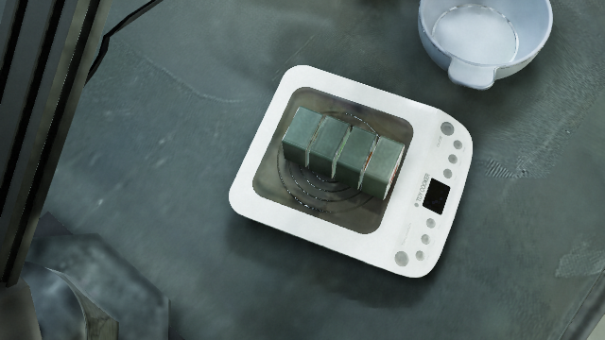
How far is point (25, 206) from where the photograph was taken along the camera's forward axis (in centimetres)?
34.5

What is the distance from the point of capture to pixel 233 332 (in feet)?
1.787

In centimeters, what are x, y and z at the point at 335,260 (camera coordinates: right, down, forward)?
(2.8, 7.7, 56.7)

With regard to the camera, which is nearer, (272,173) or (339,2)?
(272,173)

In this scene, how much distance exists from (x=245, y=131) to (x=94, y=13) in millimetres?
332

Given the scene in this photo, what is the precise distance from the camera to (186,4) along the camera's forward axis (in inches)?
26.62

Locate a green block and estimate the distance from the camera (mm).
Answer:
[381, 179], 519 mm

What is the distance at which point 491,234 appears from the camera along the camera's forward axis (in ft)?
1.882

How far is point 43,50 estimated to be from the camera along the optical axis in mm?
296

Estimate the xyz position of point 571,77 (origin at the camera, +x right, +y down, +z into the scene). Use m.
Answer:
(0.256, -0.088, 0.634)

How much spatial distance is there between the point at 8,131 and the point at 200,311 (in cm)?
27.8

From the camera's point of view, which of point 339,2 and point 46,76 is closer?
point 46,76

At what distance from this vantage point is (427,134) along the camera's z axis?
0.575m

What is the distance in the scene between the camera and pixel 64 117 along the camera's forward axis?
0.314 metres

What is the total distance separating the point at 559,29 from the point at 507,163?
15.9 cm

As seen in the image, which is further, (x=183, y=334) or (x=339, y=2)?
(x=339, y=2)

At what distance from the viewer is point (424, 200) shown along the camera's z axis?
1.822 feet

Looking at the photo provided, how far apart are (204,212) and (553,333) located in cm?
30.9
